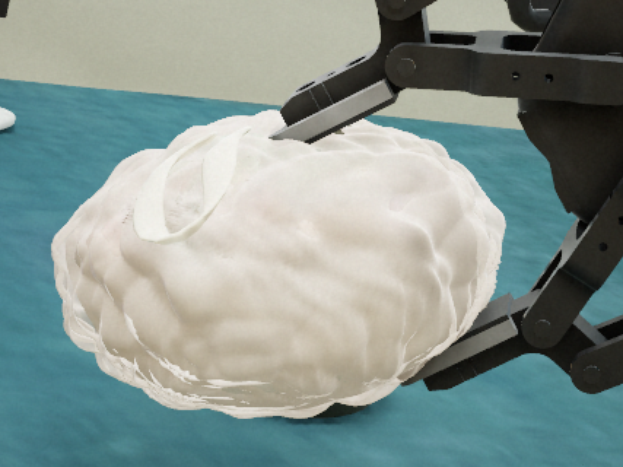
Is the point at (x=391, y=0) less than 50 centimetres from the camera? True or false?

false

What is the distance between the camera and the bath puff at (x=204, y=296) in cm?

About 66.1 centimetres from the camera.

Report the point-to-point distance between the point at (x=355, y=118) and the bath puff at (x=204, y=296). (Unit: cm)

It comes to 7.4 centimetres.

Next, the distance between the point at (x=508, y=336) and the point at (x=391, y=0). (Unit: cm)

About 10.1 centimetres, straight-line.

